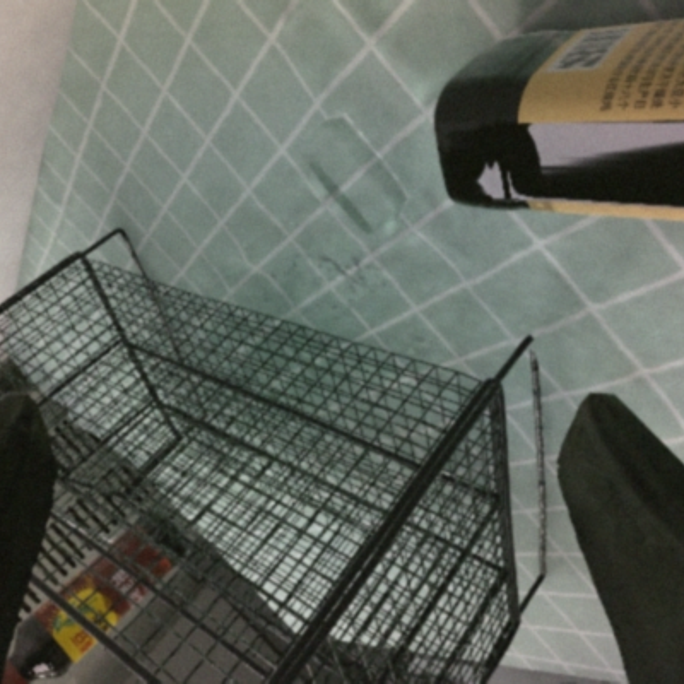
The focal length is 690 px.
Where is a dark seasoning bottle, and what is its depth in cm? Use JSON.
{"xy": [510, 115], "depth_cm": 21.6}
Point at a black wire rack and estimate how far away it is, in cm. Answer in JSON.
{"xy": [382, 534], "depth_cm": 27.7}
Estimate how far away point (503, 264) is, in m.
0.332
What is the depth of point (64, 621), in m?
0.625
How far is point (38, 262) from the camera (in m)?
0.727
